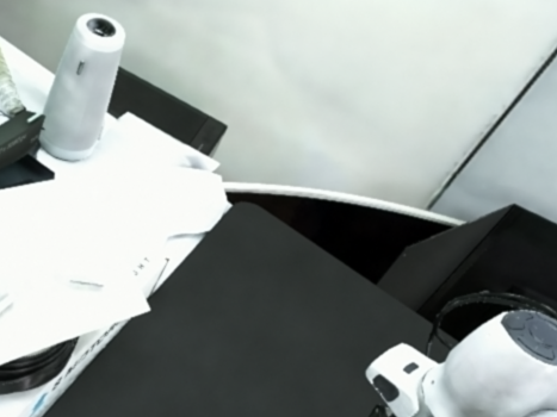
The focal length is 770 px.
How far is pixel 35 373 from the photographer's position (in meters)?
0.887

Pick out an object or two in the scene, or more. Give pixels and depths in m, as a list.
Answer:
- white tapered cylinder (87, 64): 1.231 m

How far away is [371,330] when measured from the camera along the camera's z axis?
53.72 inches

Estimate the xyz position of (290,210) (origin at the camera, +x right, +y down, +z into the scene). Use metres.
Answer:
(0.026, 0.005, 1.927)

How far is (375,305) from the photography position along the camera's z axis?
1.410m

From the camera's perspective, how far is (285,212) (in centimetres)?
192.9

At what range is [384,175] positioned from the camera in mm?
2222

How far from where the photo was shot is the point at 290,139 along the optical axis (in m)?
2.230

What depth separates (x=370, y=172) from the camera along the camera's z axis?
87.66 inches

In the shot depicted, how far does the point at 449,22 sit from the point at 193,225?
0.901 meters

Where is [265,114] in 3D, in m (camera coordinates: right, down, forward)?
(-0.041, -0.263, 2.201)

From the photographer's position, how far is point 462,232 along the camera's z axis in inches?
77.09
